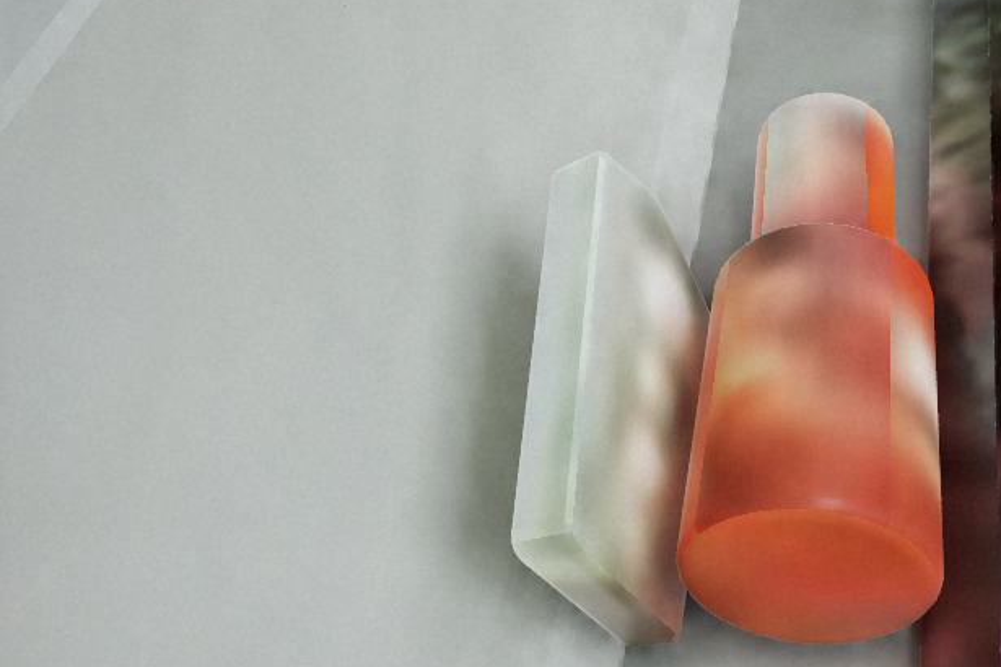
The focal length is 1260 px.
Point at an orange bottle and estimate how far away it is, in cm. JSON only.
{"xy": [790, 410], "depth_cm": 14.2}
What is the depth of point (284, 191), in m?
0.129
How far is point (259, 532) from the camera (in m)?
0.119
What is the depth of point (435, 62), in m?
0.162
